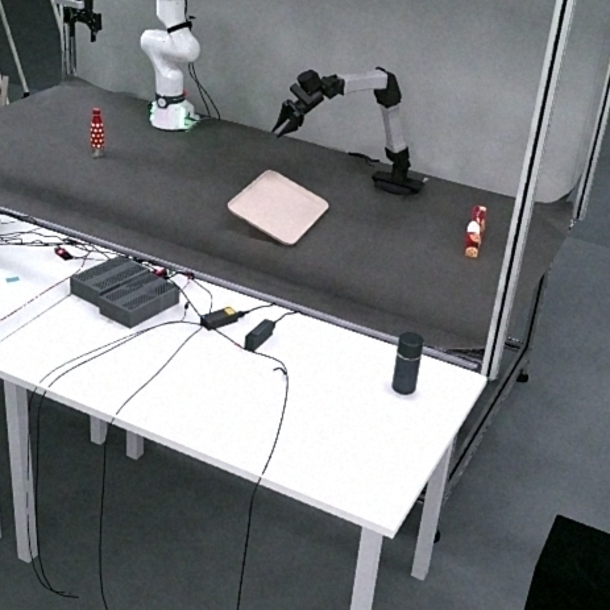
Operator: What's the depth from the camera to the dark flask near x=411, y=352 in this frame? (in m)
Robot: around 2.6 m
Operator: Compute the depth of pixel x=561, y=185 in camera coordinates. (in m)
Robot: around 3.7 m
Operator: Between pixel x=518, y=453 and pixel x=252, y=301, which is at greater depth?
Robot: pixel x=518, y=453
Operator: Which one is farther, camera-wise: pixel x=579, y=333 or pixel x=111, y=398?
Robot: pixel x=579, y=333
